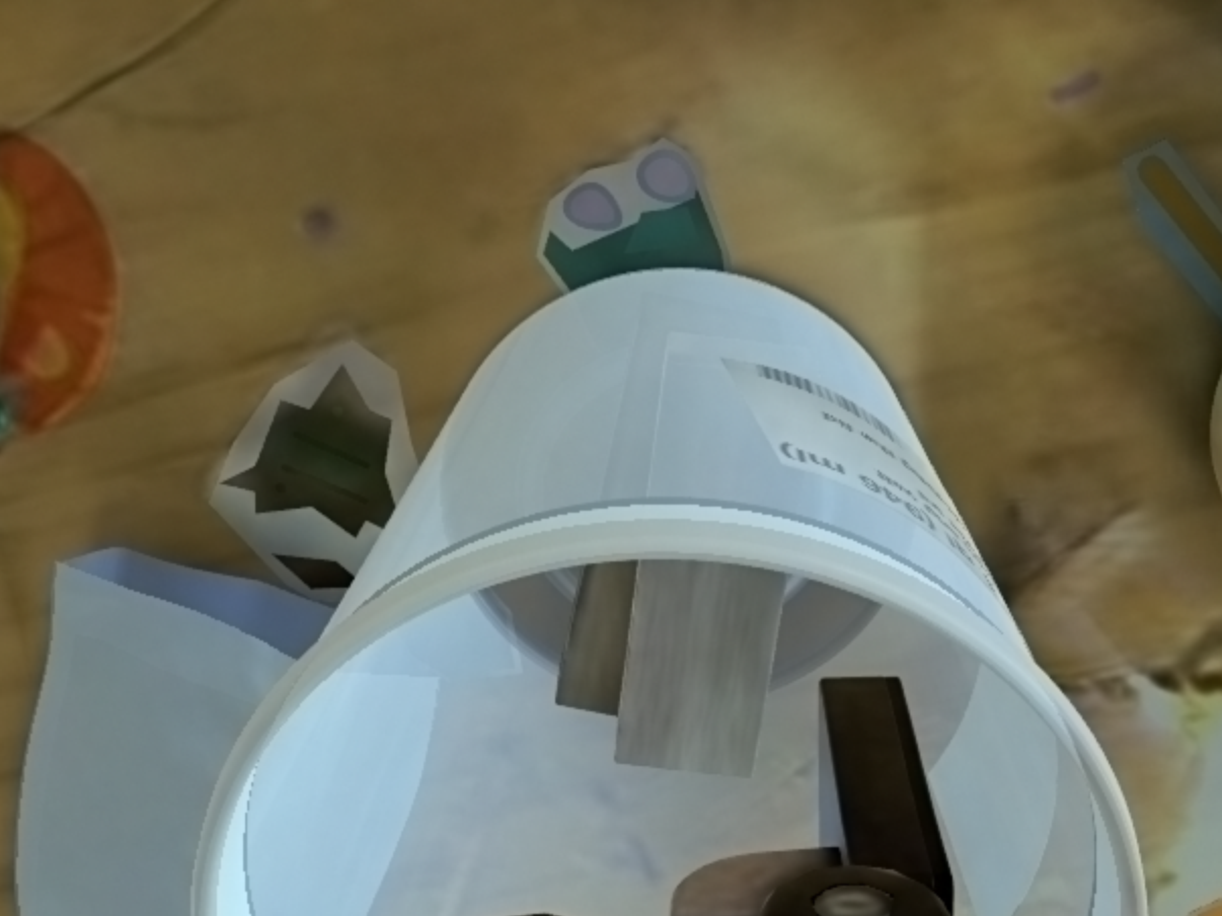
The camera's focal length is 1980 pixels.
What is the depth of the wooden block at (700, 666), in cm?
34.4
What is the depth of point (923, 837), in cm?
13.6
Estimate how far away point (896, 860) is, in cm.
13.3
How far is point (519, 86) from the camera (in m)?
0.324
